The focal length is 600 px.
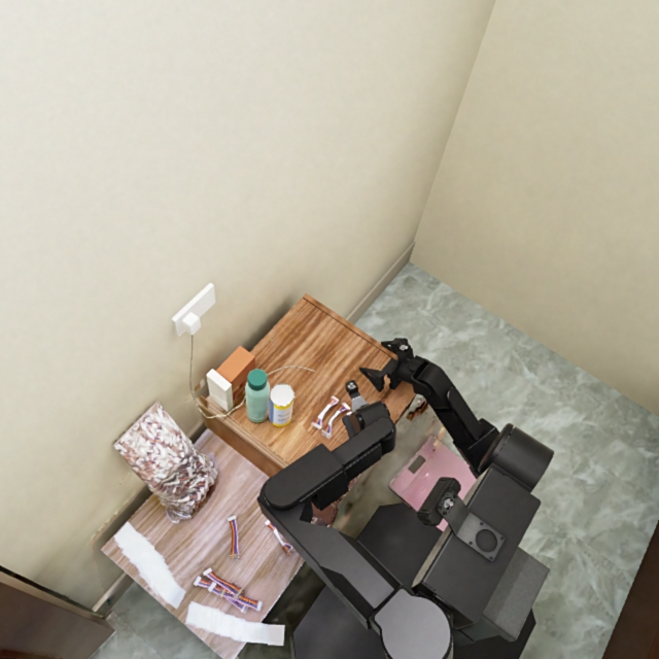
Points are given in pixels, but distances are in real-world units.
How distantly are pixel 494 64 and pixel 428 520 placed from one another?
1.549 metres

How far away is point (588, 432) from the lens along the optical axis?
2.552 metres

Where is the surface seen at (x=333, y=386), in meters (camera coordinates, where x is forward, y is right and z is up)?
(1.625, 0.010, -0.154)

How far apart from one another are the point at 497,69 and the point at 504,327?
119.3 cm

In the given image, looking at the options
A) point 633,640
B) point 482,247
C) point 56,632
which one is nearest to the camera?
point 56,632

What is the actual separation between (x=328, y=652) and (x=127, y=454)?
945 mm

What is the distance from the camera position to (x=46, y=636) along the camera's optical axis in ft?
4.842

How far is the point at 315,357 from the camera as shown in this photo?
166.5 cm

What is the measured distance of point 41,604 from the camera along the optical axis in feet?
4.293

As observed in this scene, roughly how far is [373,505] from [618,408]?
118.0 centimetres

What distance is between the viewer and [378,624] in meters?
1.022

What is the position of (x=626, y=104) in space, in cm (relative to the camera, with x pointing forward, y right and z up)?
(180.5, 88.6, 67.1)

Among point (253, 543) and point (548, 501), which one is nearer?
point (253, 543)

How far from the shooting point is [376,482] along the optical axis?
7.716 ft

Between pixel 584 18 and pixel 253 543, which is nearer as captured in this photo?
pixel 253 543

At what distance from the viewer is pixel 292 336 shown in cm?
169.3

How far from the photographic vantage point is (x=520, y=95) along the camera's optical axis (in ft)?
6.527
